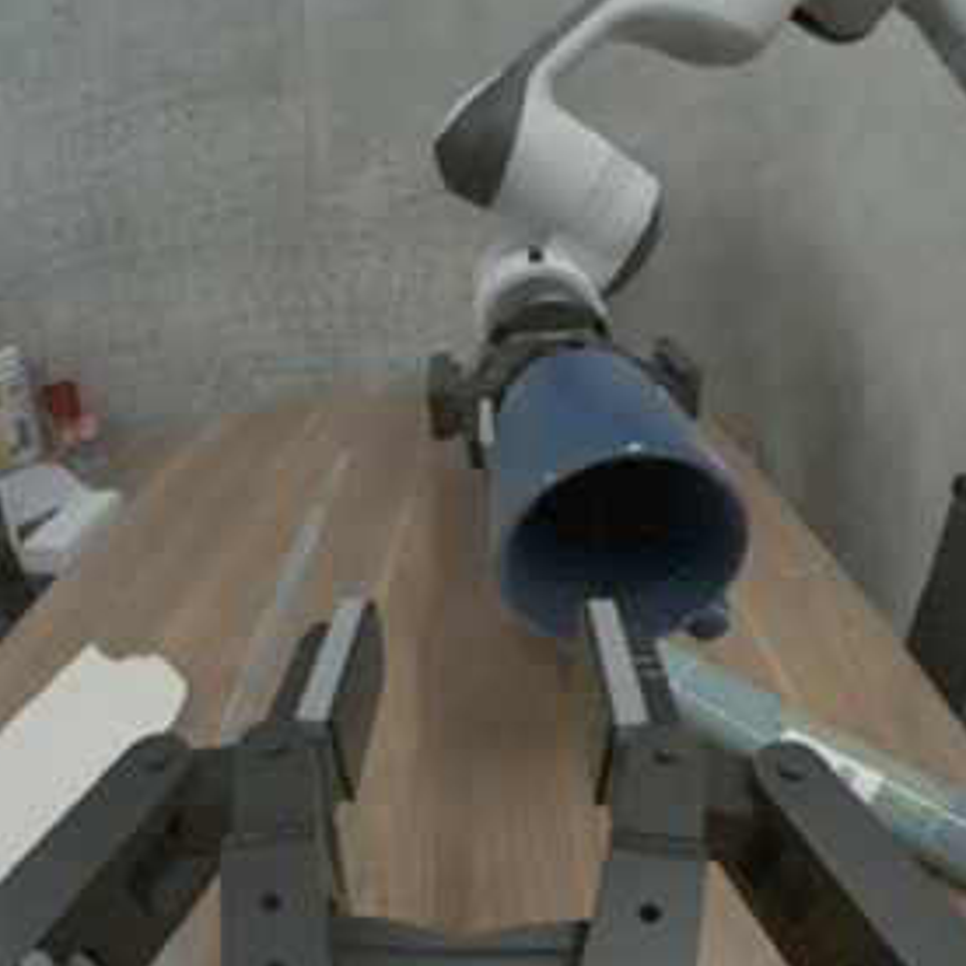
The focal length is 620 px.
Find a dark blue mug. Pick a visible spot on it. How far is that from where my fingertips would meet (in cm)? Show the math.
Where the fingertips would meet: at (477, 650), depth ≈ 12.4 cm
Dark blue mug: at (558, 523), depth ≈ 26.5 cm
Forward = object depth - fingertip depth = 26.5 - 12.4 = 14.1 cm
Right of the fingertips ≈ 2.9 cm
Down from the fingertips ≈ -1.4 cm
Total distance = sqrt(forward^2 + right^2 + down^2) = sqrt(14.1^2 + 2.9^2 + (-1.4)^2) = 14.5 cm
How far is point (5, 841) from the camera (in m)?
0.237
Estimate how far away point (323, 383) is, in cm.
97.0
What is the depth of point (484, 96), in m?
0.376
